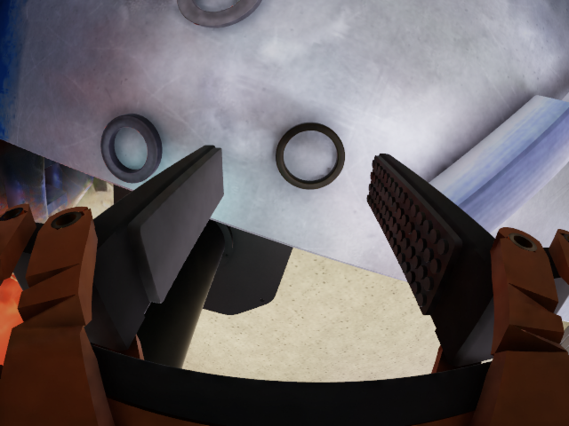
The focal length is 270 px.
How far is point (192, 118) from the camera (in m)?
0.134
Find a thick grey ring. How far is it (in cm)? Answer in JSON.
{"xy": [243, 7], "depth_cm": 10.2}
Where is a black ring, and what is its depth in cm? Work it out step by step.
Position in the image: (327, 178)
Edges: (275, 156), (344, 156)
Size in pixels = 344 - 275 = 69 px
True size ≈ 3.6 cm
Depth = focal length * true size / size in pixels = 270 * 3.6 / 69 = 14.1 cm
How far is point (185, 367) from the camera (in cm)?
162.0
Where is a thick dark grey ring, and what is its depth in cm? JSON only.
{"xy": [156, 159], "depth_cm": 13.8}
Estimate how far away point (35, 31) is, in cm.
10.1
